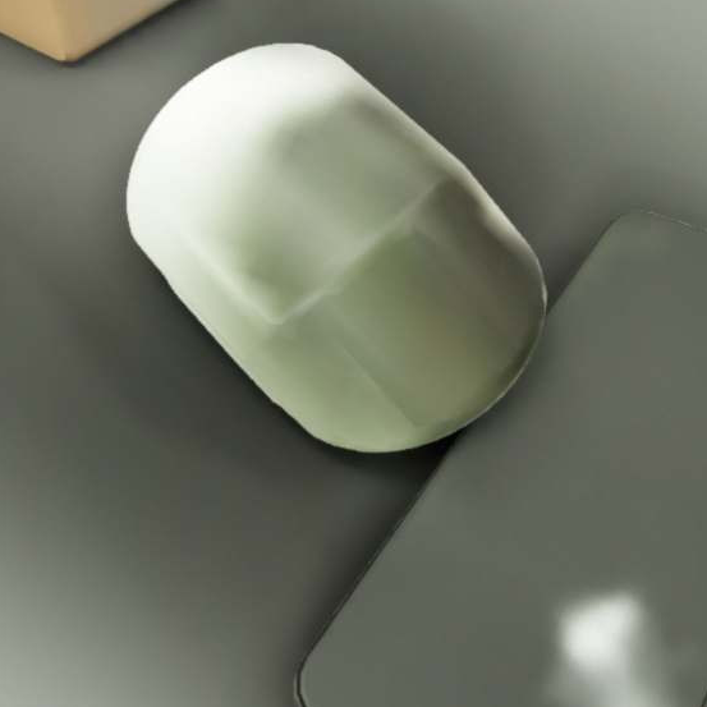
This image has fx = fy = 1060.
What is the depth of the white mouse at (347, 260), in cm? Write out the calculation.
Physical span ≈ 8.2 cm
Opposite edges: (185, 85), (485, 410)
Span in the image = sqrt((485 - 185)^2 + (410 - 85)^2) = 442 px
Distance = focal length * physical span / span in the image = 1060 * 8.2 / 442 = 19.7 cm
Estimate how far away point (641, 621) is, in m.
0.18
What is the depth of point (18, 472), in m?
0.21
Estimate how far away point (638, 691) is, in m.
0.18
